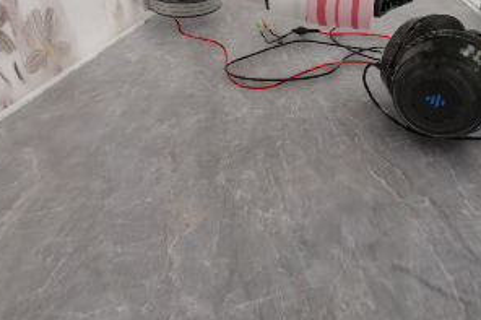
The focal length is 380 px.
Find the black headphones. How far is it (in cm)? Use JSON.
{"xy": [441, 78], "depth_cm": 35.7}
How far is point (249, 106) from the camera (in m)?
0.480
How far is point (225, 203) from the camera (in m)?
0.328
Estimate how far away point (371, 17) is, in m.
0.250
